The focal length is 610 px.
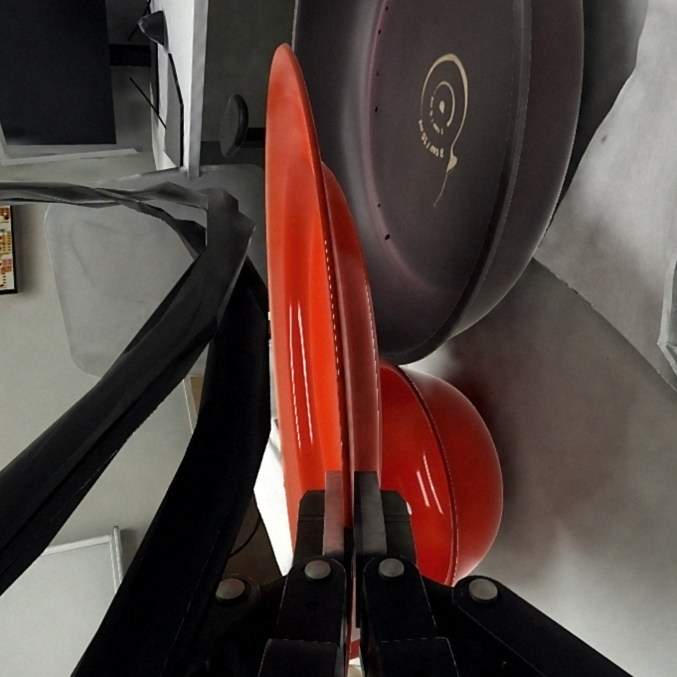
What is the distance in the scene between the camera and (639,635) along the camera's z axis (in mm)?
281

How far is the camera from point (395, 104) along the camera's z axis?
44.2 cm

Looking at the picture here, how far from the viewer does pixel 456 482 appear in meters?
0.325

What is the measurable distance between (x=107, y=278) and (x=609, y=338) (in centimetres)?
143.5

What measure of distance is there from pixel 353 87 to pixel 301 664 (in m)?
0.465

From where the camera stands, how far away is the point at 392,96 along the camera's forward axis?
44.5 cm

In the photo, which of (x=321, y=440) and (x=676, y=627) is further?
(x=321, y=440)

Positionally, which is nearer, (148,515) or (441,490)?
(441,490)

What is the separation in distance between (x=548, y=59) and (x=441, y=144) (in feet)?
0.498

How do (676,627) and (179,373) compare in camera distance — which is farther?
(676,627)

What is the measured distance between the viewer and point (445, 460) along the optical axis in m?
0.320

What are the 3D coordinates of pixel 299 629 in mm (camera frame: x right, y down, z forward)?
(-7, 55, 113)

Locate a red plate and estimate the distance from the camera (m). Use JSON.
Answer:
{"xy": [307, 301], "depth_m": 0.342}

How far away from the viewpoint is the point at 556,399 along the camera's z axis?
318mm

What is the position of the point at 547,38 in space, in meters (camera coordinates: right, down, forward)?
(0.081, -0.116, 0.235)

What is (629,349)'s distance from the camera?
26.8 centimetres

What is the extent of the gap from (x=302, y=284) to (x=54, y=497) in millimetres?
314

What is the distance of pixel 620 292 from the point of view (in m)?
0.235
